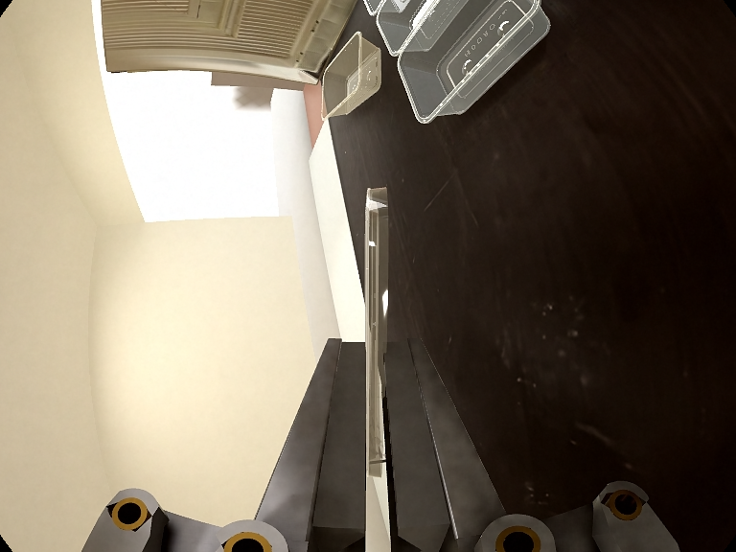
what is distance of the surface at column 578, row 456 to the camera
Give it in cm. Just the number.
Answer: 17.7
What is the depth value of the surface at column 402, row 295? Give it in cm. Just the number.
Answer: 40.6
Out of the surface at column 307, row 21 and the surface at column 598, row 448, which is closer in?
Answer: surface at column 598, row 448
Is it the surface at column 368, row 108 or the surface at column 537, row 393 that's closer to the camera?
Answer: surface at column 537, row 393
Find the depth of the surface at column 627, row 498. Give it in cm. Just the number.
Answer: 2.5
